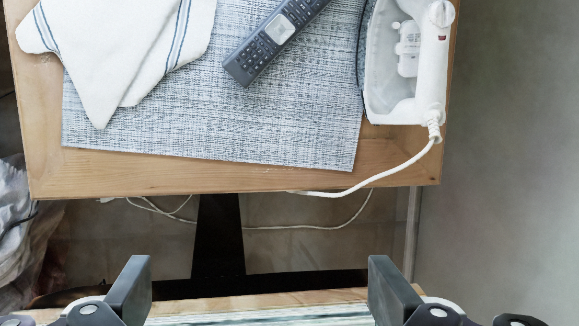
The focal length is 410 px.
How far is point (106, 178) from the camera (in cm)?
62.5
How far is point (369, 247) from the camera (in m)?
1.378
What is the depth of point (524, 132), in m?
0.843
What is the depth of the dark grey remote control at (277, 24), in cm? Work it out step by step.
Physical size ≈ 4.8 cm
Edge pixels: (268, 15), (293, 39)
Size in the image = √((293 − 268)² + (39 − 15)²) = 35 px
Depth = focal length × physical size / size in the image = 410 × 4.8 / 35 = 56.2 cm
